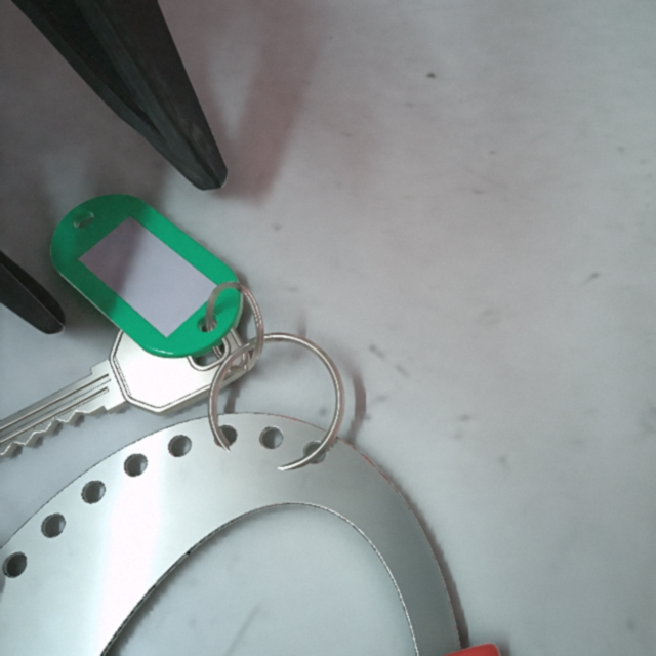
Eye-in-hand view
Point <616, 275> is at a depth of 12.3 centimetres.
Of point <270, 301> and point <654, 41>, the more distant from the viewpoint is point <654, 41>.
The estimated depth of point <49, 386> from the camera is 12.3 centimetres.
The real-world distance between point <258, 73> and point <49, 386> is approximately 8.8 centimetres.
